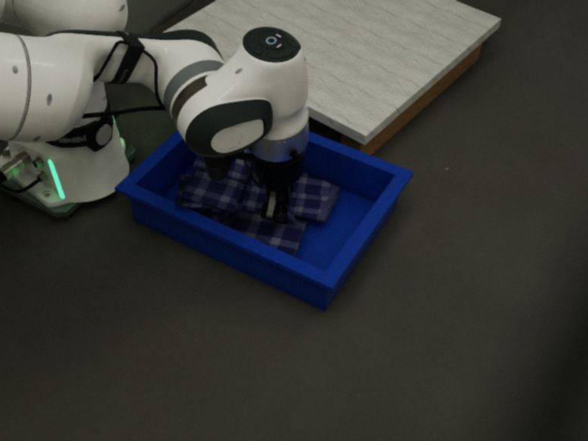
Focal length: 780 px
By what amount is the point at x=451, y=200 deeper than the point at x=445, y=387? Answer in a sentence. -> The depth offset of the point at x=451, y=200 relative to the point at x=445, y=387 is 24.9 cm.
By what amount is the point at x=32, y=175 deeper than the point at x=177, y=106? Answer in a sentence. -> The depth offset of the point at x=32, y=175 relative to the point at x=177, y=106 is 32.6 cm.
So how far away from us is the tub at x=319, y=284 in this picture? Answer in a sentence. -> The distance from the camera to the tub at x=319, y=284 comes out to 107.4 cm.
